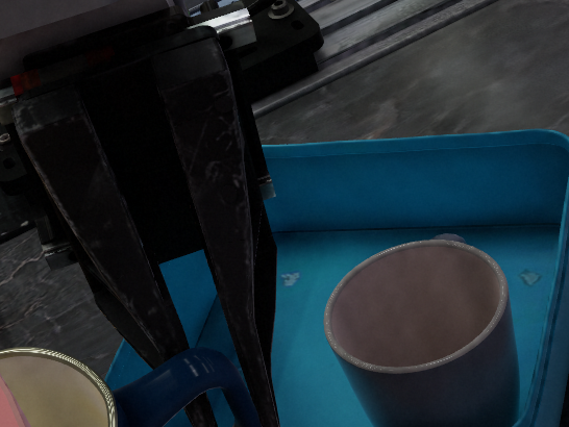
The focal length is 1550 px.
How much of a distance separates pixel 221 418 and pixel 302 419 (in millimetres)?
39

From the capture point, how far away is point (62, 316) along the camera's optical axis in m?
0.78

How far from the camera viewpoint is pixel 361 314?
23.82 inches

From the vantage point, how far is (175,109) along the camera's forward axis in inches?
17.46

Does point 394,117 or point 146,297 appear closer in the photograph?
point 146,297

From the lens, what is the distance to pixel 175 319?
465mm

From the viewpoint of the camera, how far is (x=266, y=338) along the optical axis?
500 millimetres

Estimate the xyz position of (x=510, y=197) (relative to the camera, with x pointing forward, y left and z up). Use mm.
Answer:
(717, -105, 7)

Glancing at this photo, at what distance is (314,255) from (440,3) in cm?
21.7

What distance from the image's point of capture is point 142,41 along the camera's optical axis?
0.46 metres

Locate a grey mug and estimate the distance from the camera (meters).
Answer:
[402, 307], 0.616 meters

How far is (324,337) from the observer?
0.71 meters

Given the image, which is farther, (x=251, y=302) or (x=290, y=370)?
(x=290, y=370)

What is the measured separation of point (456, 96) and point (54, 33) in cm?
40.8

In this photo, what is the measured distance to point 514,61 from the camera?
83.3cm

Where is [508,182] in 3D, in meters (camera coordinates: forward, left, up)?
(0.711, -0.103, 0.014)

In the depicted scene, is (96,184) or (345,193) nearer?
(96,184)

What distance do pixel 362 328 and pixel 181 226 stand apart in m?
0.12
